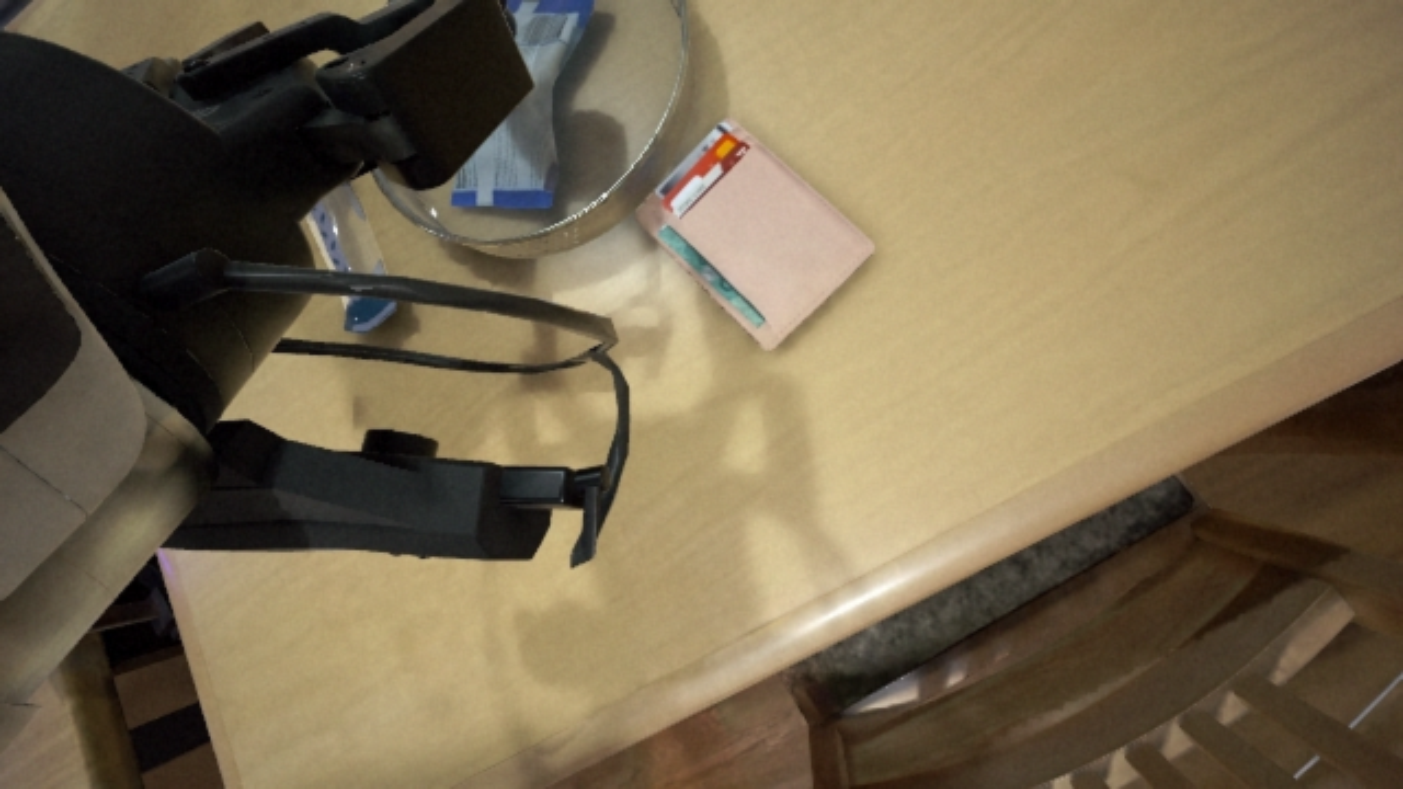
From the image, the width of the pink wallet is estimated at 0.077 metres.
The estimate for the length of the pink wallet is 0.111 metres.
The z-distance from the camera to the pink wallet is 0.267 metres.
